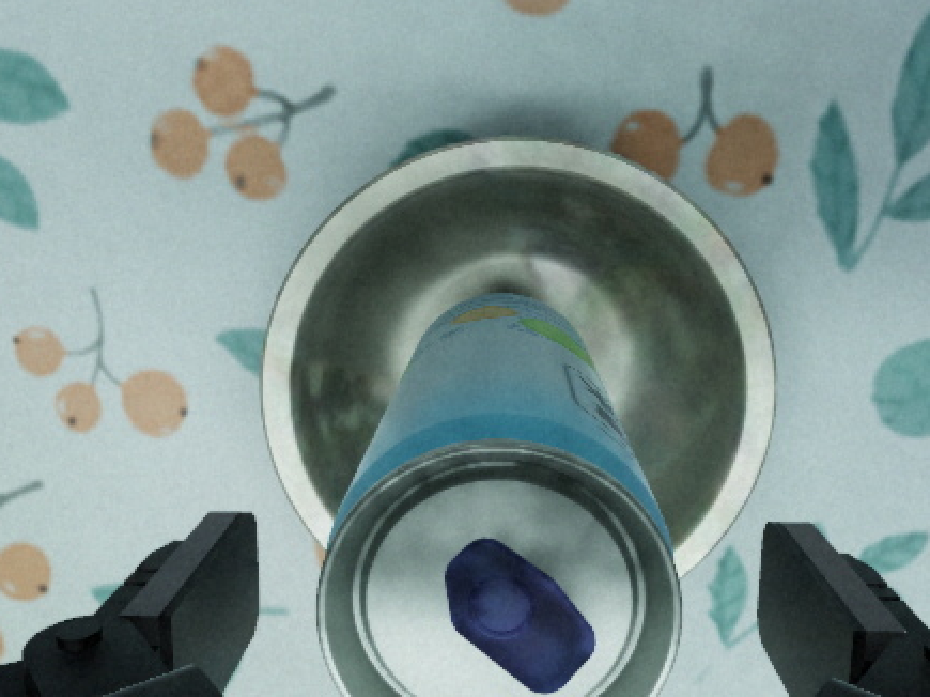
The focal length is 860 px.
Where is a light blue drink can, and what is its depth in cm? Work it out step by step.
Position in the image: (488, 638)
Opposite edges: (334, 520), (664, 520)
Size in the image = 664 − 334 = 330 px
Real size ≈ 5.0 cm
Distance = focal length × real size / size in the image = 860 × 5.0 / 330 = 13.0 cm
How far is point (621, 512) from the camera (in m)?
0.127
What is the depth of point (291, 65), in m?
0.255
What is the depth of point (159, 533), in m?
0.283
